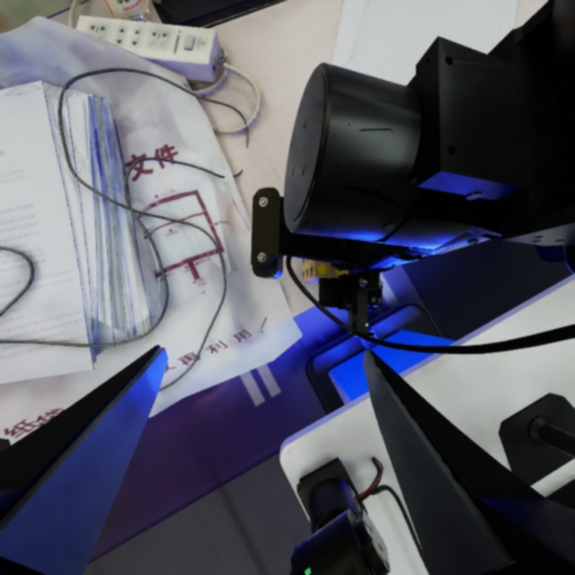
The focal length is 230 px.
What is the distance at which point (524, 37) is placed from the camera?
0.08m

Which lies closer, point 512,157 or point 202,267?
point 512,157

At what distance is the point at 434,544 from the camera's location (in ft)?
0.21

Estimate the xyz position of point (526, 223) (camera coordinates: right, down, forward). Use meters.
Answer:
(0.081, -0.022, 0.078)

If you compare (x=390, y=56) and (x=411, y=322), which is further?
(x=411, y=322)

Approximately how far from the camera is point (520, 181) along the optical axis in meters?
0.08

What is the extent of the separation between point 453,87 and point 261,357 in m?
0.31

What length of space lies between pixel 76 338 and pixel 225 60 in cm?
42.3

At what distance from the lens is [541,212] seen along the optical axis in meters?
0.08

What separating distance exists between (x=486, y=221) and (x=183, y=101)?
1.301ft

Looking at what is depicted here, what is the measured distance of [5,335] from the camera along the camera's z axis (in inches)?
10.08

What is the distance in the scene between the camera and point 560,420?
32.7cm

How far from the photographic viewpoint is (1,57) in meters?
0.27

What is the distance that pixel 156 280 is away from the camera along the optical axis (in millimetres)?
309

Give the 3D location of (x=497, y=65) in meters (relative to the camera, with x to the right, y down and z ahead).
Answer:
(0.071, -0.075, 0.079)

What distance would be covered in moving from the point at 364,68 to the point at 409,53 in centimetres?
7.7

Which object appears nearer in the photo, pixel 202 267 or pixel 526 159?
pixel 526 159
